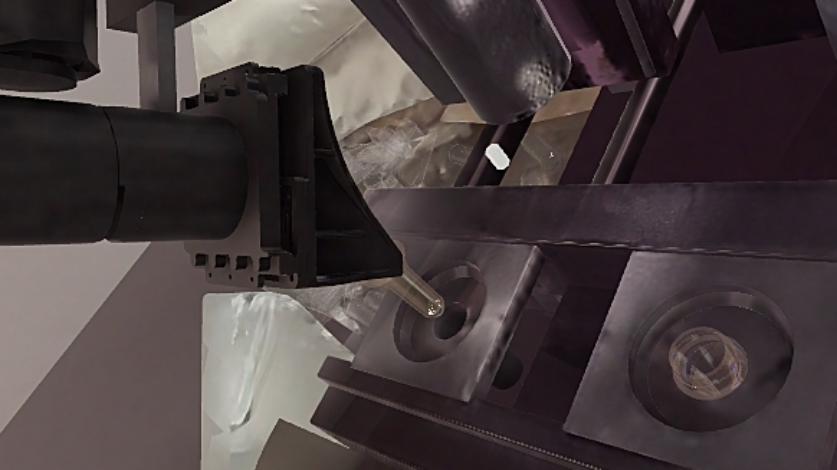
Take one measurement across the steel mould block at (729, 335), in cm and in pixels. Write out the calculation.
Physical size ≈ 9.5 cm
Endpoints: (690, 468), (752, 258)
Size in the image = √((752 − 690)² + (468 − 258)²) = 219 px
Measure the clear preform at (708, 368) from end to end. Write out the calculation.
Physical size ≈ 3.0 cm
Endpoints: (708, 328), (708, 399)
Size in the image = 399 − 328 = 71 px
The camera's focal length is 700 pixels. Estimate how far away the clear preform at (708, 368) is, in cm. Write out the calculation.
Distance from the camera = focal length × physical size / size in the image = 700 × 3.0 / 71 = 29.6 cm
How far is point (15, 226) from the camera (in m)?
0.252
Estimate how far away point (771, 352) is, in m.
0.291
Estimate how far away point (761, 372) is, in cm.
28.9
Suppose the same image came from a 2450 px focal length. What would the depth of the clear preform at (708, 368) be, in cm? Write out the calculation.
Distance from the camera = focal length × physical size / size in the image = 2450 × 3.0 / 71 = 103.5 cm
